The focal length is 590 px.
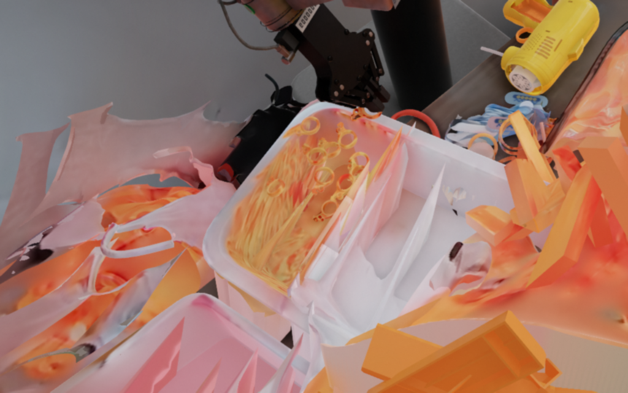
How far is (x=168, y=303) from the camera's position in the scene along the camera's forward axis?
87.2 centimetres

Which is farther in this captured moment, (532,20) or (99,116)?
(99,116)

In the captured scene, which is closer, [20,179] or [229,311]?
[229,311]

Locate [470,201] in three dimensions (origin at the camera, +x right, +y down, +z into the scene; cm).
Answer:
(17.9, 0.6, 67.4)

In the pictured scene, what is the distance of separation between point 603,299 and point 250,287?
1.147 ft

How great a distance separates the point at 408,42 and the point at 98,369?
78.2 cm

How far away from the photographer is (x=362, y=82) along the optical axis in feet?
2.043

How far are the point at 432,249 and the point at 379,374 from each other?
0.354m

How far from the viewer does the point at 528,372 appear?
30.7 cm

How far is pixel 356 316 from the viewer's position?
2.211 feet

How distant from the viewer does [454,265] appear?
0.544 m

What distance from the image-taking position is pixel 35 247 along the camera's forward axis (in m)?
0.860

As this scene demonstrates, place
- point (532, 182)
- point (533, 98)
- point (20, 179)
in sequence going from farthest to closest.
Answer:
1. point (20, 179)
2. point (533, 98)
3. point (532, 182)

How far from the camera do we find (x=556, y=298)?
44.1 cm

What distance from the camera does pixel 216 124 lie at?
100.1 cm

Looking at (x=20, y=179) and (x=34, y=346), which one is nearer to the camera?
(x=34, y=346)

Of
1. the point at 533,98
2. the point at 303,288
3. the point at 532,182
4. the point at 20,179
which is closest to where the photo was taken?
the point at 532,182

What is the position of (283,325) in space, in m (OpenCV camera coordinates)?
(-0.035, 0.147, 0.668)

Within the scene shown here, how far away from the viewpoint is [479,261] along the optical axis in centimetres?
52.6

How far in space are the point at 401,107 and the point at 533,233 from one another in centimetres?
73.9

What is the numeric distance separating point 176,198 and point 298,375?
1.381 ft

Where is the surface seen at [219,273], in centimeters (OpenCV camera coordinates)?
(-10.6, 8.6, 65.5)

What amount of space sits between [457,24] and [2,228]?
1.073 m
